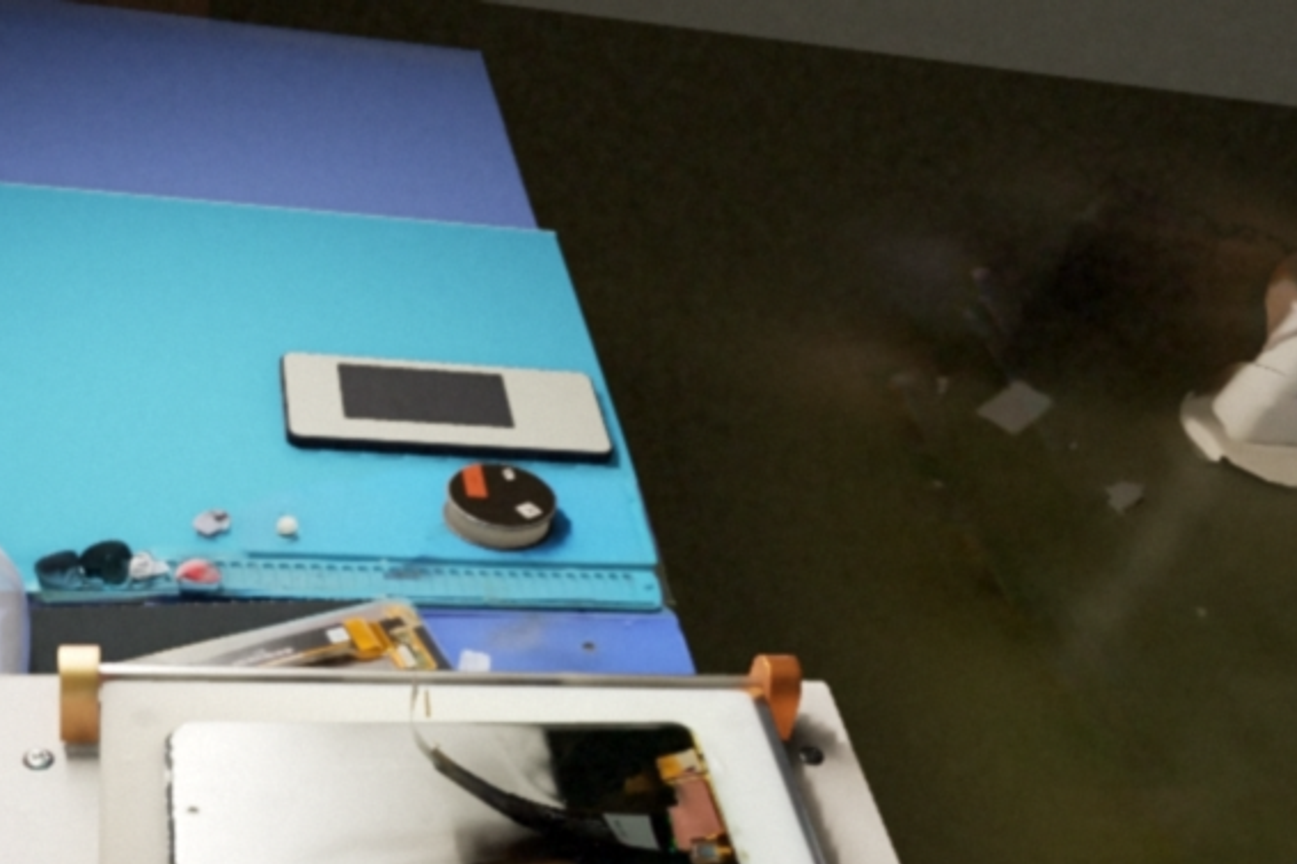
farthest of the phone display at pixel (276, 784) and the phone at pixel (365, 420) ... the phone
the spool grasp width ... 5.1 centimetres
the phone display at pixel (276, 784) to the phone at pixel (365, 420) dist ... 36.8 centimetres
